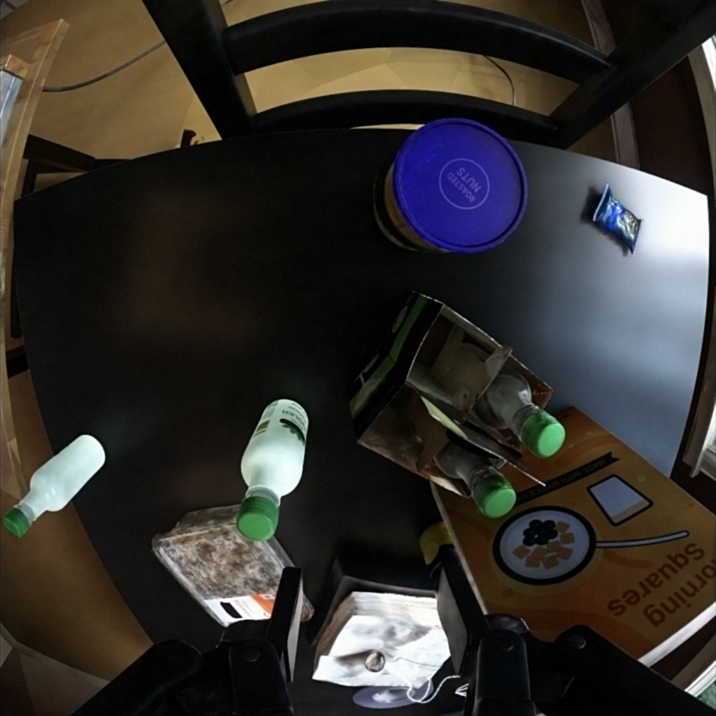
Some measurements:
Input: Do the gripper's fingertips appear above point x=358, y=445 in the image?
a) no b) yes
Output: a
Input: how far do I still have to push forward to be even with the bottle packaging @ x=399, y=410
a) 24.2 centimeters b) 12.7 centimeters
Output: a
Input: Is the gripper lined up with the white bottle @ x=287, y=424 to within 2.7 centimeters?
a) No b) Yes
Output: a
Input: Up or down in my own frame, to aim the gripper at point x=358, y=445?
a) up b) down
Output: b
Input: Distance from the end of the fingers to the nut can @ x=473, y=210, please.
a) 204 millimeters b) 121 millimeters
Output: a
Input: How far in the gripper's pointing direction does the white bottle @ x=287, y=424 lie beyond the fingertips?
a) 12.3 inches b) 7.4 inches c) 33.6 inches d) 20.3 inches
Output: b
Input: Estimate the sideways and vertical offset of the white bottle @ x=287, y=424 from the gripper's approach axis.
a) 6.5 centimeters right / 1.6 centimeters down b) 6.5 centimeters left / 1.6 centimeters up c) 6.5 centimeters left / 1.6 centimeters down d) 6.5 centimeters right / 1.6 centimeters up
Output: b
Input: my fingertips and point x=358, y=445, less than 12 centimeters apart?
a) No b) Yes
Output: a
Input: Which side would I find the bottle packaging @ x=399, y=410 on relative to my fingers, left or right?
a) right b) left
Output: a
